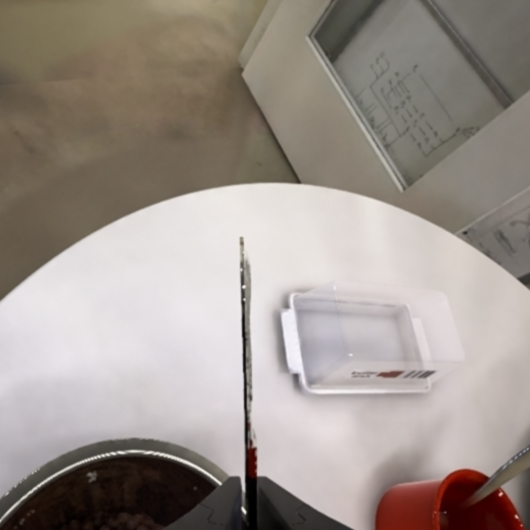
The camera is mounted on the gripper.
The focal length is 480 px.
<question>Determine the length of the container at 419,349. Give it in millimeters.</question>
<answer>About 153mm</answer>
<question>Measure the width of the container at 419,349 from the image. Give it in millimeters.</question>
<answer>About 103mm</answer>
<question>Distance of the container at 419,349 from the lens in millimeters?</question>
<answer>About 431mm</answer>
